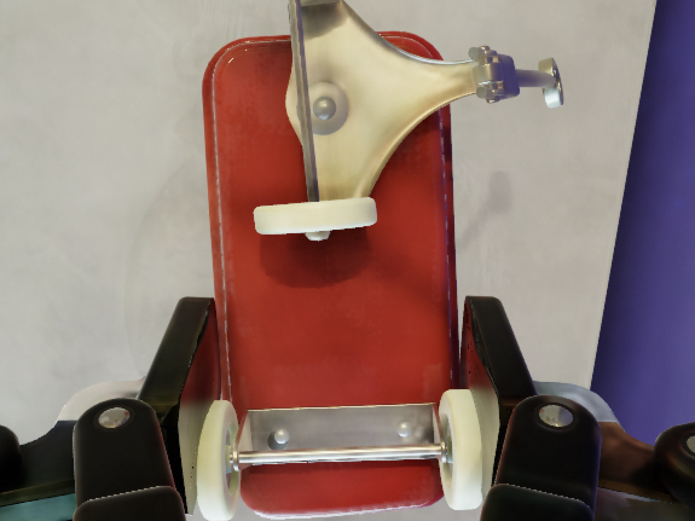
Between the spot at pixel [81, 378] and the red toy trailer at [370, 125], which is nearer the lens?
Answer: The red toy trailer at [370, 125]
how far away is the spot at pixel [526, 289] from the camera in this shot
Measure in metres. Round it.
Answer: About 0.26 m
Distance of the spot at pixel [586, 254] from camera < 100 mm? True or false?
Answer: False
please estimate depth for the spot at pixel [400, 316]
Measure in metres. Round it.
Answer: About 0.16 m
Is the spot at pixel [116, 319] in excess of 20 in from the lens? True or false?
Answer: False
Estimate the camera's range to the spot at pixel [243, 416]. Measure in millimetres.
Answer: About 154 mm
